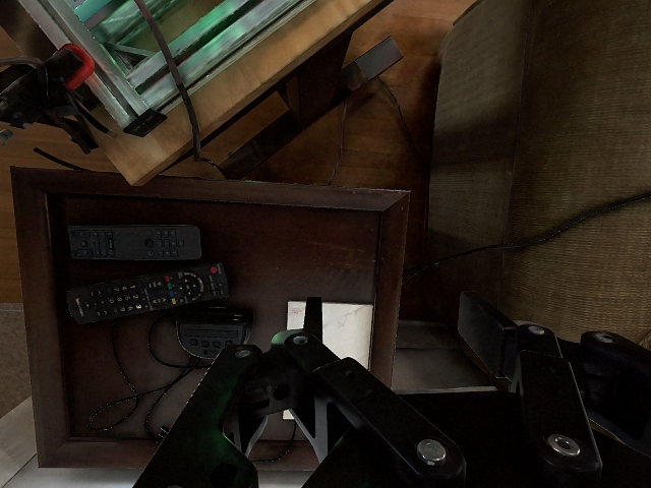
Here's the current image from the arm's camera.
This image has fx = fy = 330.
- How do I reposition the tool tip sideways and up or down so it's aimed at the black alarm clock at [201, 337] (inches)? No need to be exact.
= left: 7, down: 6
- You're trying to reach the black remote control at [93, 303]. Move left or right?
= left
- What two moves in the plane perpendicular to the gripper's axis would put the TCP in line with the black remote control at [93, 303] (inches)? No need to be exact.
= left: 13, down: 5
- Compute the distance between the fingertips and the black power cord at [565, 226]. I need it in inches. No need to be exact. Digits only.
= 17
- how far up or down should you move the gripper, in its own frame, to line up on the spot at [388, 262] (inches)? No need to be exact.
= down: 3
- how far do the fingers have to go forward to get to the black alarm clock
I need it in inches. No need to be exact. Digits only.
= 10
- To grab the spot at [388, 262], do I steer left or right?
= right
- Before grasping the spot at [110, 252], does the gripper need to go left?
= Yes
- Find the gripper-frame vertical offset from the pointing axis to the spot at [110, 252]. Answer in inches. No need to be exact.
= down: 2
